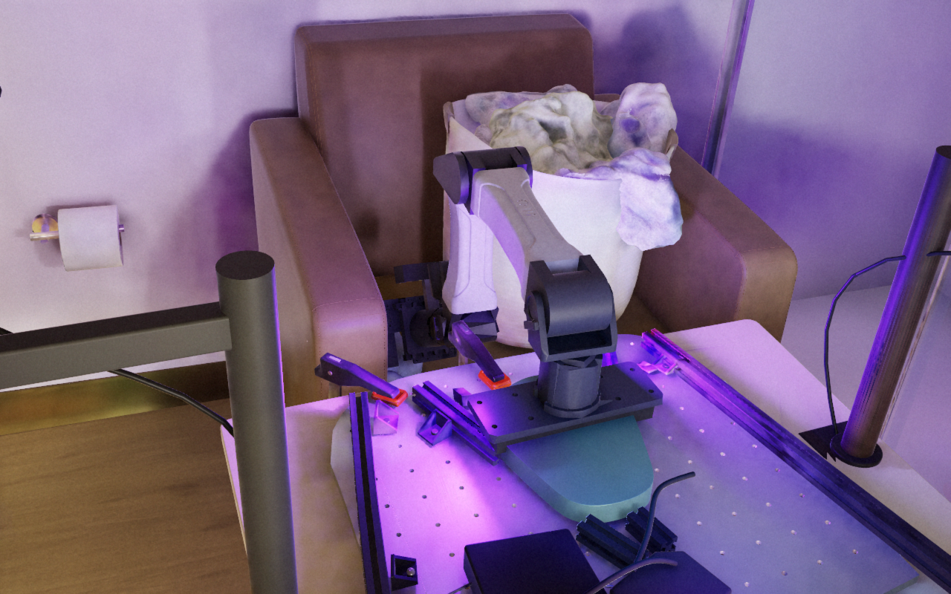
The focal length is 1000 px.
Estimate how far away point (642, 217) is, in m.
1.514
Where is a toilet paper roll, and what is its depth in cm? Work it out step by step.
Pixel: (79, 239)
Endpoints: (59, 240), (121, 234)
Size in the image = sqrt((121 - 59)^2 + (240 - 234)^2) = 62 px
Physical size ≈ 11.1 cm
Distance = focal length * physical size / size in the image = 1000 * 11.1 / 62 = 179.0 cm
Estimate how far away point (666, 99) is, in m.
1.669
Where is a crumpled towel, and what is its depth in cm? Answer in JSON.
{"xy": [646, 179], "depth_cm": 147.7}
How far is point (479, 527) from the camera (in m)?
0.947
